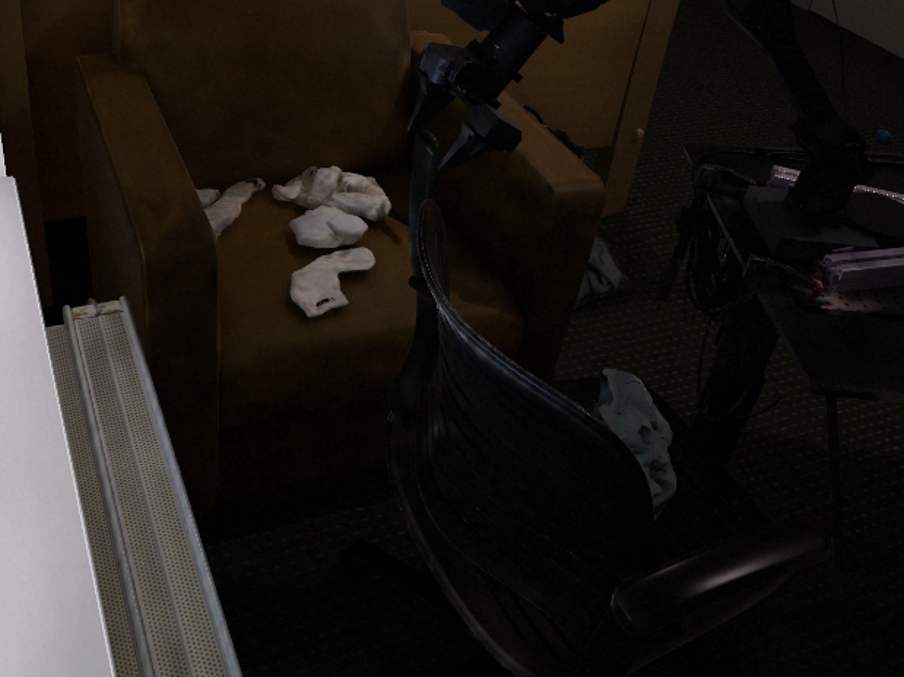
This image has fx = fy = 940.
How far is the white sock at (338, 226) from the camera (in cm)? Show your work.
Real size ≈ 14.7 cm
Endpoints: (289, 226), (368, 226)
Apparent size = 368 - 289 = 79 px
Depth = focal length × real size / apparent size = 940 × 14.7 / 79 = 174.9 cm
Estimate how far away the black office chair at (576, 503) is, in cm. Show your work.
Real size ≈ 56.1 cm
Endpoints: (388, 469), (830, 550)
Apparent size = √((830 - 388)² + (550 - 469)²) = 449 px
Depth = focal length × real size / apparent size = 940 × 56.1 / 449 = 117.4 cm
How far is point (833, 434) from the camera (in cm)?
144.9
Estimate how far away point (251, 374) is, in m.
1.518
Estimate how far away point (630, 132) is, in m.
2.648
